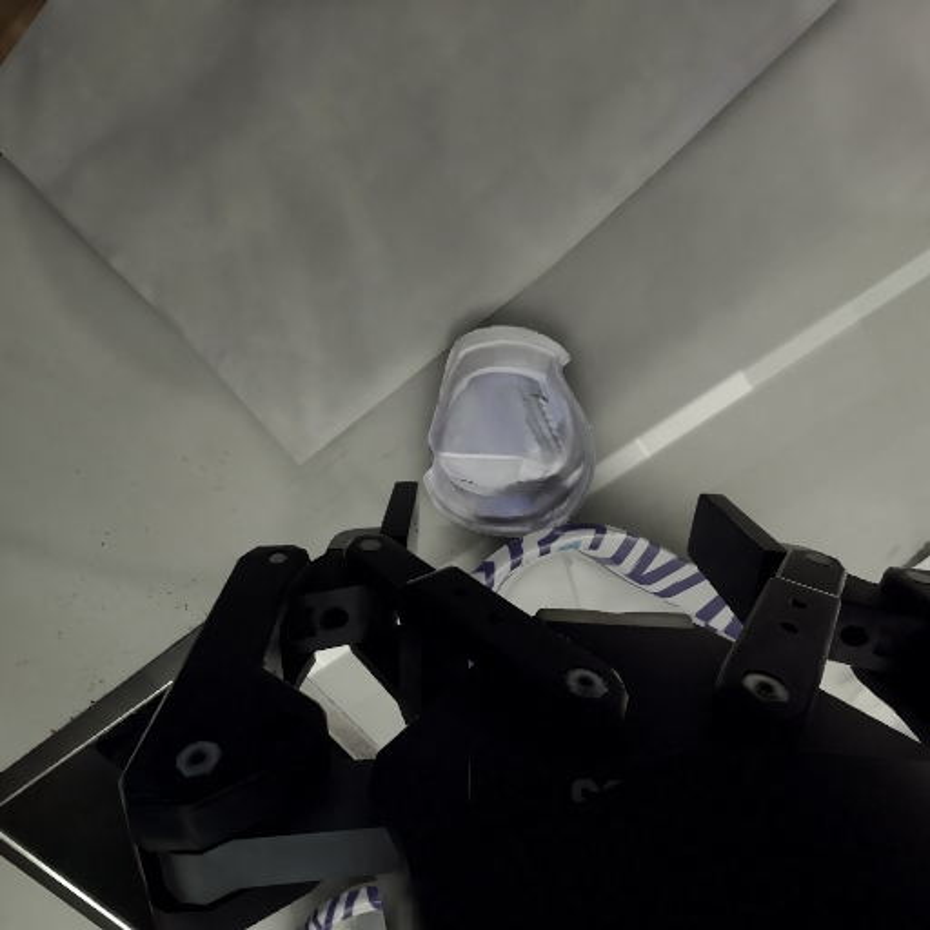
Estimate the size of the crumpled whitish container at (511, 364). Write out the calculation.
Actual span: about 9.3 cm
Opposite edges: (490, 535), (541, 334)
Span in the image = sqrt((541 - 490)^2 + (535 - 334)^2) = 207 px
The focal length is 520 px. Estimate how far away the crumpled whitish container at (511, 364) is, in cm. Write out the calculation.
Depth = focal length * actual span / span in the image = 520 * 9.3 / 207 = 23.4 cm
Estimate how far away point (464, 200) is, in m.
0.203
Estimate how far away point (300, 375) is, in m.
0.230
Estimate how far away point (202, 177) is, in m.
0.205
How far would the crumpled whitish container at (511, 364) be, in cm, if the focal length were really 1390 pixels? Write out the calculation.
Depth = focal length * actual span / span in the image = 1390 * 9.3 / 207 = 62.4 cm
